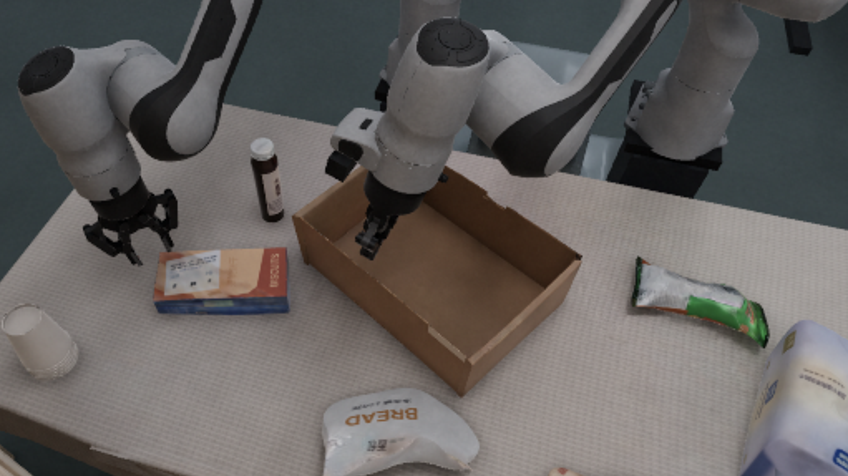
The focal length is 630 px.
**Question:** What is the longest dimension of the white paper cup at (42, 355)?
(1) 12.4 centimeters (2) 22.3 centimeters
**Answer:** (1)

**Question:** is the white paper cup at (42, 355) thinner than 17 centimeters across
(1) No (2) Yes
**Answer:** (2)

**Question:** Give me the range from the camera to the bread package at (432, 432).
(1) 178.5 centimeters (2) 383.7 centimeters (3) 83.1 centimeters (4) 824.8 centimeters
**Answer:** (3)

